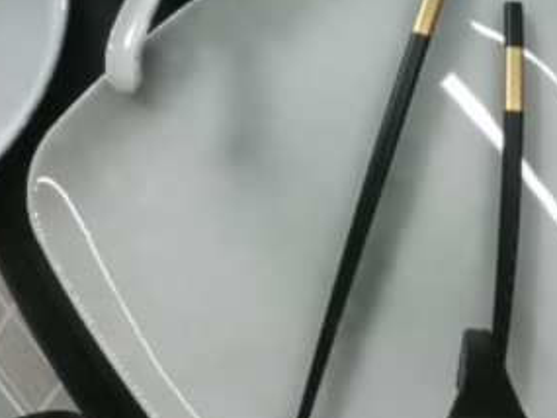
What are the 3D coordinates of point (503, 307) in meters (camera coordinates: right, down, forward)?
(0.076, 0.033, 0.143)

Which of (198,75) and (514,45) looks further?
(198,75)

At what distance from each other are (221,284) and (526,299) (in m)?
0.117

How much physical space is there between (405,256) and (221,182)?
7.4 cm

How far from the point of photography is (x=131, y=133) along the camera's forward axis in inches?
7.25

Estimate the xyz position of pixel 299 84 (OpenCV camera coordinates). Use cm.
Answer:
(0.7, -4.6, 17.0)

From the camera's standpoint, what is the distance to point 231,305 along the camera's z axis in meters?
0.181

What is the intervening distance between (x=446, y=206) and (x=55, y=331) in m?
0.184

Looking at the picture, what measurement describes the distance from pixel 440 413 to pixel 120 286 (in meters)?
0.141

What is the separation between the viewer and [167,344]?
0.190 metres

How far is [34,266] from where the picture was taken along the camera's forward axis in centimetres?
21.3

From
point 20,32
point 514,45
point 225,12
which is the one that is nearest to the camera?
point 514,45

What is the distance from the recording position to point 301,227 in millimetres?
172

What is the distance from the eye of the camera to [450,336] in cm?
16.1

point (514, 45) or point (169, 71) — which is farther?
point (169, 71)

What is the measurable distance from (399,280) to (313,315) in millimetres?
35

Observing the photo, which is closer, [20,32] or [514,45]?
[514,45]

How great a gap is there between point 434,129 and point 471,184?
0.078 feet

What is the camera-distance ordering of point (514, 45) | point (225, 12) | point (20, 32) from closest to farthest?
point (514, 45) → point (225, 12) → point (20, 32)

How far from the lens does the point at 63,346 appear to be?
0.668ft

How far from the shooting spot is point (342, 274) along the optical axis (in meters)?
0.159

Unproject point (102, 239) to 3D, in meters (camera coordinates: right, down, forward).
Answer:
(-0.075, 0.011, 0.189)

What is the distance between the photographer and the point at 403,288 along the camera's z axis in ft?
0.540
